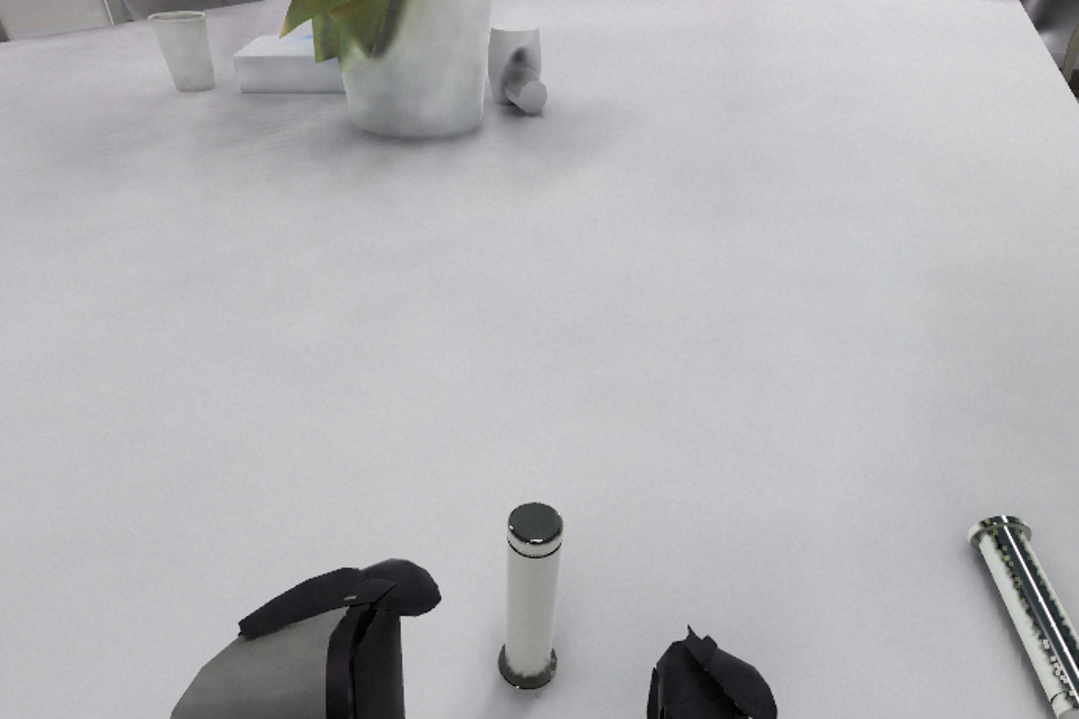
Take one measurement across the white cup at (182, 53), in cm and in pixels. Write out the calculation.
Real size ≈ 7.6 cm
Edge pixels: (177, 12), (187, 91)
Size in the image = sqrt((187 - 177)^2 + (91 - 12)^2) = 80 px
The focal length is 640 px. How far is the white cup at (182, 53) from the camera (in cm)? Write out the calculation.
Distance from the camera = focal length * real size / size in the image = 640 * 7.6 / 80 = 60.8 cm
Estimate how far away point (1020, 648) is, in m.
0.176
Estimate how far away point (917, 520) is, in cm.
21.1
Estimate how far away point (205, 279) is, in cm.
33.7
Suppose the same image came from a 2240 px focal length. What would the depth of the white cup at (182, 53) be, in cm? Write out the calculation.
Distance from the camera = focal length * real size / size in the image = 2240 * 7.6 / 80 = 212.8 cm
